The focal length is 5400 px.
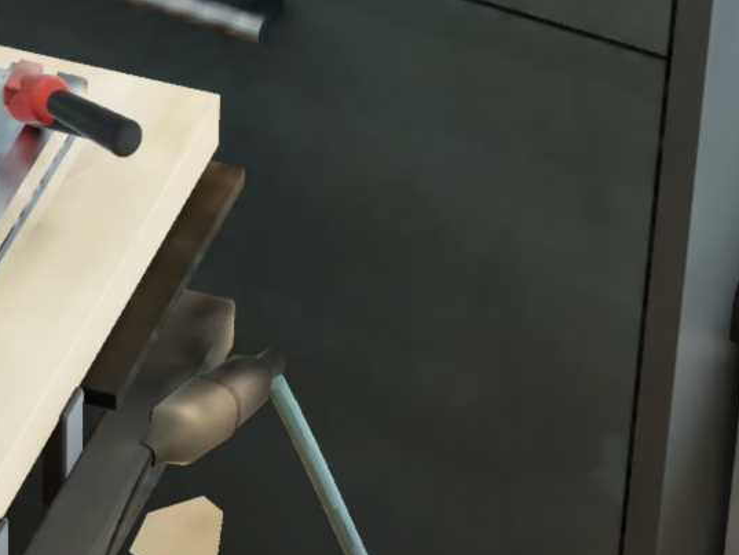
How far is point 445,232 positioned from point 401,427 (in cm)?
15.1

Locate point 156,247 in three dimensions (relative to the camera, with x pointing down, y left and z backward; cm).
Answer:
(-1.5, 10.3, -261.7)

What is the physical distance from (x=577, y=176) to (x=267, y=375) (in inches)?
13.97

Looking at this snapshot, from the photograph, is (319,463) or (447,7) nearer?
(319,463)

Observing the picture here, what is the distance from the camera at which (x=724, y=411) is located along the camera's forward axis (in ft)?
10.136

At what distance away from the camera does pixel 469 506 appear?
10.126 ft

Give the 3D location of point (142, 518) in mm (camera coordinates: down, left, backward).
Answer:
(143, 135, -3209)

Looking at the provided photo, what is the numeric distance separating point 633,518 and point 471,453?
10.1cm

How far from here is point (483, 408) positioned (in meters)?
3.038

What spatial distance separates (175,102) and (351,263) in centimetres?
37.3

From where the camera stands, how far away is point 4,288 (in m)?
2.542

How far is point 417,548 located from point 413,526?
16 mm

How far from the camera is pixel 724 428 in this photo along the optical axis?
310.2 centimetres

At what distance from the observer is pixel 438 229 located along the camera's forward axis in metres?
2.976

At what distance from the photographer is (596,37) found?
2852mm

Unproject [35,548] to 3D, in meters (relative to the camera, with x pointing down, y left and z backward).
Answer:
(0.125, 0.155, -2.495)

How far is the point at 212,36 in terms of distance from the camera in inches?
116.78

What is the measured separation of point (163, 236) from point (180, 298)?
3.8cm

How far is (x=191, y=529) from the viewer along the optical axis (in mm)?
2533
